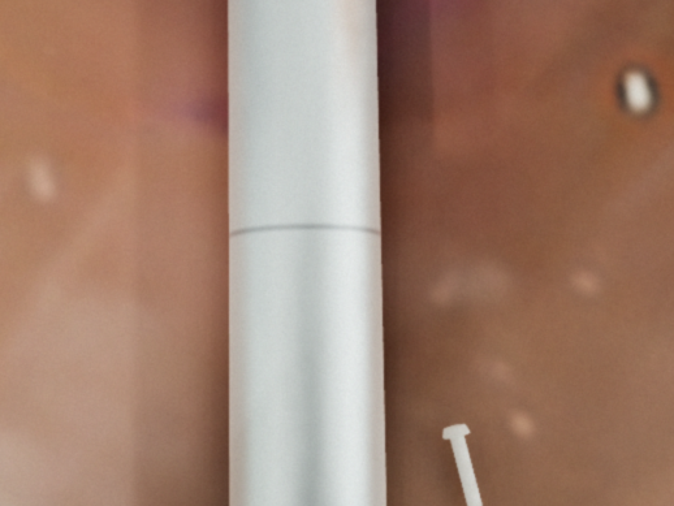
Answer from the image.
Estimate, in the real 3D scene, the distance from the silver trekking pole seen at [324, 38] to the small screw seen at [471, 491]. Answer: roughly 0.060 m
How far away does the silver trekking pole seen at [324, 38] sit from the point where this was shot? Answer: roughly 0.110 m
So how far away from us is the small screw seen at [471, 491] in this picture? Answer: roughly 0.124 m
